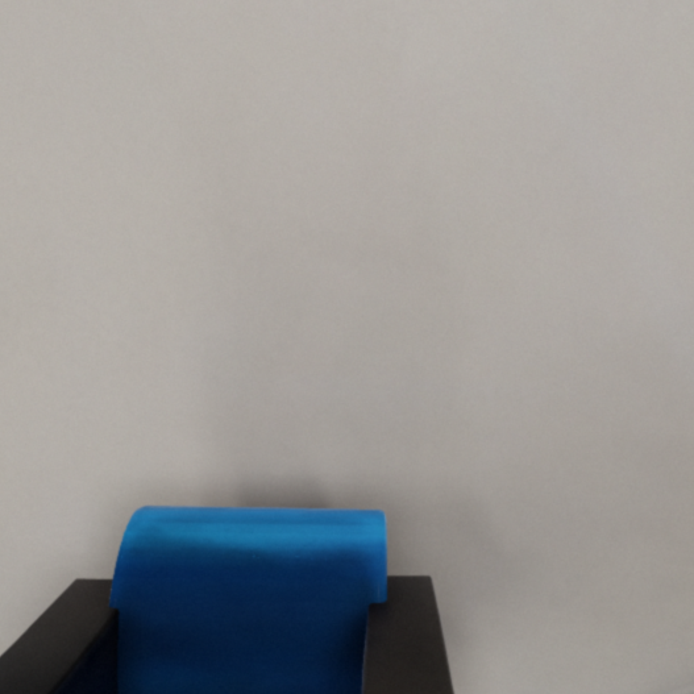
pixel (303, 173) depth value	93 millimetres
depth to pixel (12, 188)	94 millimetres
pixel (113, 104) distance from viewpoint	93 millimetres
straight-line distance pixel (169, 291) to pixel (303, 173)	24 millimetres
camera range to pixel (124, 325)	96 millimetres
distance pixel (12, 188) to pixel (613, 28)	82 millimetres
